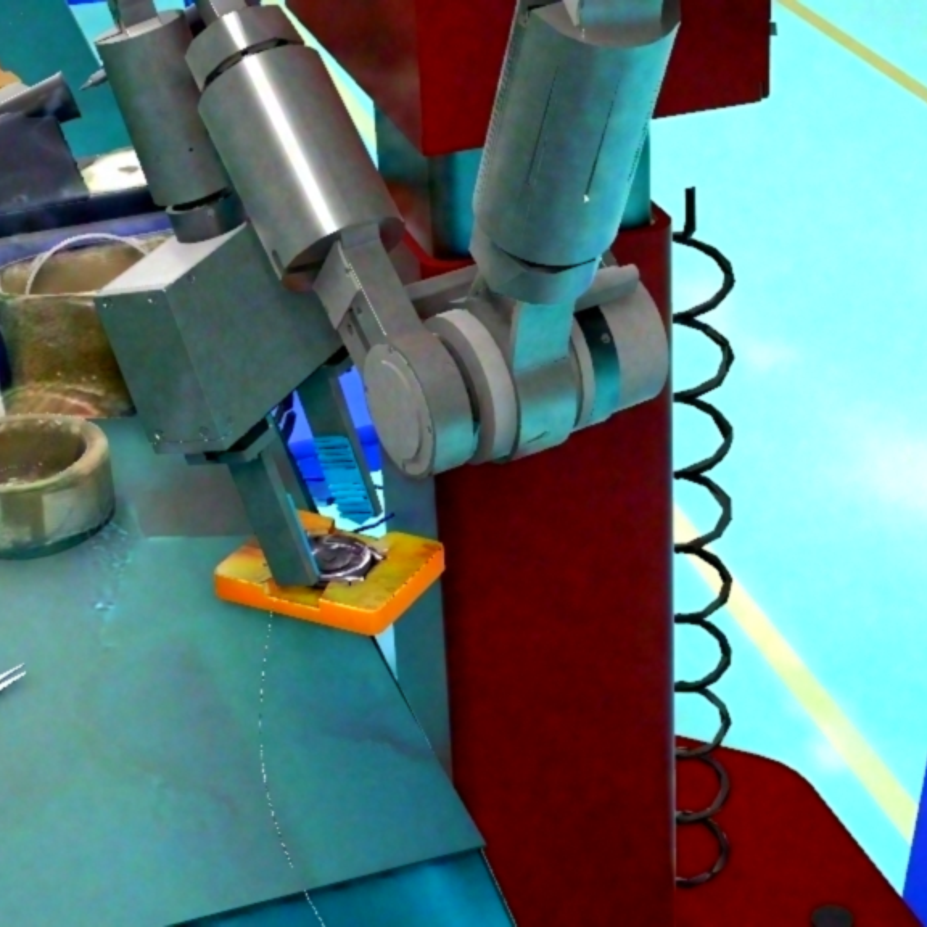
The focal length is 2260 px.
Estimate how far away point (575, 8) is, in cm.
80.5
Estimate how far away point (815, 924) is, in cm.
149.1
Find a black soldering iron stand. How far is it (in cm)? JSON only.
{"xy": [18, 155], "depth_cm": 132.6}
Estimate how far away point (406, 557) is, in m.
1.140
